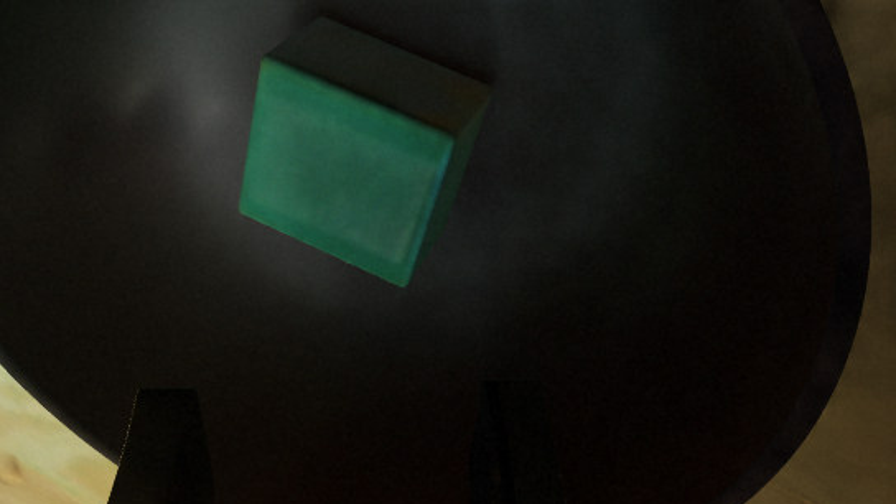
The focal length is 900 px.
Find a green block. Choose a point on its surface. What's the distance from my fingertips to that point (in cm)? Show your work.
Where the fingertips would meet: pixel (340, 428), depth ≈ 12.1 cm
Green block: pixel (361, 140), depth ≈ 16.7 cm
Forward = object depth - fingertip depth = 16.7 - 12.1 = 4.6 cm
Right of the fingertips ≈ 0.2 cm
Down from the fingertips ≈ -4.7 cm
Total distance = √(forward² + right² + down²) = √(4.6² + 0.2² + (-4.7)²) = 6.6 cm
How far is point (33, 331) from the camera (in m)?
0.198
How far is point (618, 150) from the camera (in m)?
0.176
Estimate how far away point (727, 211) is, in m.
0.157
